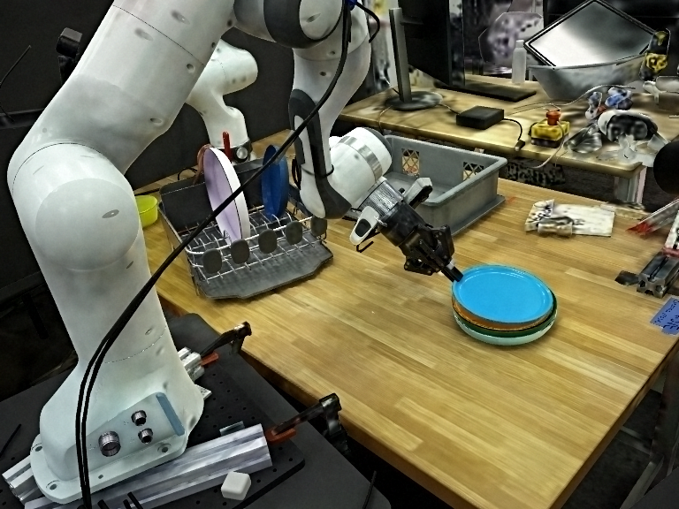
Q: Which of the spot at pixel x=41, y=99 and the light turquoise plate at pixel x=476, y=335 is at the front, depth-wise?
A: The light turquoise plate at pixel x=476, y=335, it seems.
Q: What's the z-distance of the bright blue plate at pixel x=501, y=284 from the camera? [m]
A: The depth is 1.100 m.
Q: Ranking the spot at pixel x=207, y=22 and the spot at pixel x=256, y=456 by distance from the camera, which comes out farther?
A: The farther one is the spot at pixel x=256, y=456.
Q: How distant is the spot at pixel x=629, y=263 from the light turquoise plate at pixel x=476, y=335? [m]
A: That's roughly 0.404 m.
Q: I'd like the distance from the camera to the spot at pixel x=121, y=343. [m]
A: I'd estimate 0.685 m.
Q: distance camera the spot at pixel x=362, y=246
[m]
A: 1.391 m, roughly.
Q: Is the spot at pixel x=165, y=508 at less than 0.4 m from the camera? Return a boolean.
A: False
